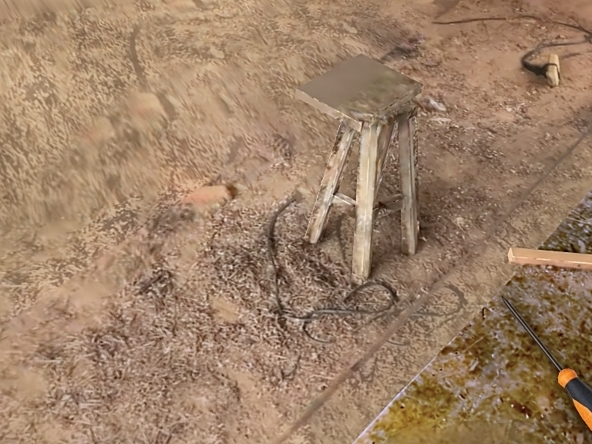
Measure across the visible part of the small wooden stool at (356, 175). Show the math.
Real size ≈ 59.3 cm
Edge pixels: (355, 283), (359, 54)
Size in the image = sqrt((359 - 355)^2 + (283 - 54)^2) = 229 px
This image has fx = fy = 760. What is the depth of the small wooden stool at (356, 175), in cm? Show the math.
Distance from the camera = focal length * real size / size in the image = 760 * 59.3 / 229 = 196.8 cm
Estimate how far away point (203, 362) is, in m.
1.735
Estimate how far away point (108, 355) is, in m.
1.709
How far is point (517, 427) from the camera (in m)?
0.800
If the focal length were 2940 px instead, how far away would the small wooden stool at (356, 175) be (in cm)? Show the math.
Distance from the camera = focal length * real size / size in the image = 2940 * 59.3 / 229 = 761.3 cm
